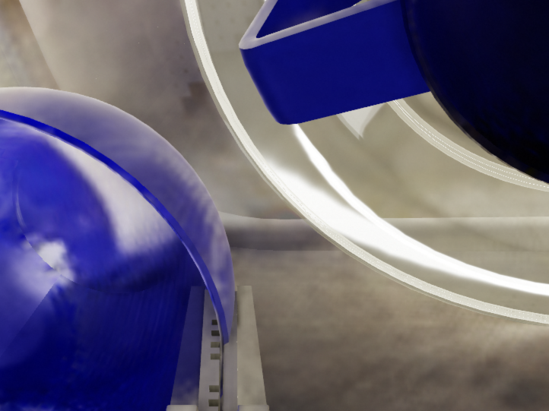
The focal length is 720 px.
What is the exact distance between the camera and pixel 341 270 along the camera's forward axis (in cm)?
25.1

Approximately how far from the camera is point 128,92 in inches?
9.32

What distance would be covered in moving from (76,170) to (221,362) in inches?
3.14

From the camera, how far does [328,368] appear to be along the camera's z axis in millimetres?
224

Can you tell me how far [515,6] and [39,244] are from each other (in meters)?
0.15

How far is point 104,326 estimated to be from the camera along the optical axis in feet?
0.72

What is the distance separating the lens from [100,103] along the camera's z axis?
0.548ft

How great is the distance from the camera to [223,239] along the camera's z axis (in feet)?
0.56

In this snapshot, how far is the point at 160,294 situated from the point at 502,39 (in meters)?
0.12

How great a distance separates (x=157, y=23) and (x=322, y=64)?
11.0 centimetres

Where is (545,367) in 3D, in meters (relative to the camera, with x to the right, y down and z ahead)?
(0.078, 0.047, 0.209)

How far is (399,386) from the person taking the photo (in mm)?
215

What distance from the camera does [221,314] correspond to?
6.00 inches

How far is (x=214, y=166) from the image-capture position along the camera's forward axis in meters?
0.25

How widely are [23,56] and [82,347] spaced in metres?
0.10

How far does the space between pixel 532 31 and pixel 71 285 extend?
0.15 meters

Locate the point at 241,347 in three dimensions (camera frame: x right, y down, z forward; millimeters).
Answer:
(-7, 31, 154)

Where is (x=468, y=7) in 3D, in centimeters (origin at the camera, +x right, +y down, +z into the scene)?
(3.6, -3.6, 13.8)
